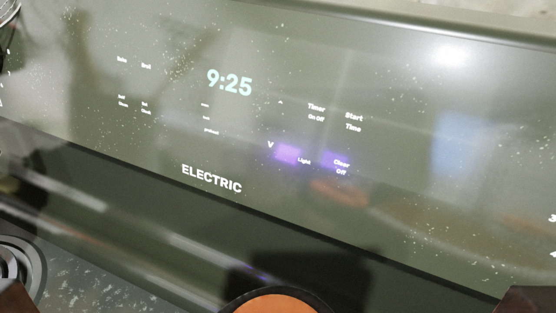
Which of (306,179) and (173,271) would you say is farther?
(173,271)

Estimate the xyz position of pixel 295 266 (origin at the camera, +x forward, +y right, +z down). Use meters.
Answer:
(0.302, 0.018, 0.111)

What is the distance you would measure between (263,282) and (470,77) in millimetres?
266

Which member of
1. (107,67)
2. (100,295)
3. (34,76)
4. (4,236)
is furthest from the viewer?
(4,236)

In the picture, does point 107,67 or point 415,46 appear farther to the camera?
point 107,67

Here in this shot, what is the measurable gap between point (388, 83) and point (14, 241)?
444 millimetres

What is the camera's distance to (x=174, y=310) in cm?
30.9

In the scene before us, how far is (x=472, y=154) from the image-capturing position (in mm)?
157

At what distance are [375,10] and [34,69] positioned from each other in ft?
0.91

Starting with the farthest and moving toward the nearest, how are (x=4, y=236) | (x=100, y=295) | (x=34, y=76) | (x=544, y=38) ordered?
(x=4, y=236), (x=100, y=295), (x=34, y=76), (x=544, y=38)

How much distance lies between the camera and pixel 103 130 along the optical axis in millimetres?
250

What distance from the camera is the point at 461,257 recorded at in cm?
17.8

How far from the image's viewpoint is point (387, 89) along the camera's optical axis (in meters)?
0.16

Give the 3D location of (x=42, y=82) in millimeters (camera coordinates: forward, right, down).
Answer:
(256, -202, -64)

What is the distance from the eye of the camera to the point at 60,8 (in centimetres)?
22.6

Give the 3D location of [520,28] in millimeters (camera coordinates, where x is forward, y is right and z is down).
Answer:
(147, 120, -63)

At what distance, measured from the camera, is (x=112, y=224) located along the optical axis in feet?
1.21

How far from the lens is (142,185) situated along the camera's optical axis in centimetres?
33.2

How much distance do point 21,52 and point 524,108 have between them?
0.36 m

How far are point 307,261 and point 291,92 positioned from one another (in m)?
0.18

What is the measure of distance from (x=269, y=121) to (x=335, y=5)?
2.99 inches

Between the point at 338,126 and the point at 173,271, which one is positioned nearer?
the point at 338,126

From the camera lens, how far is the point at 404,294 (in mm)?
263
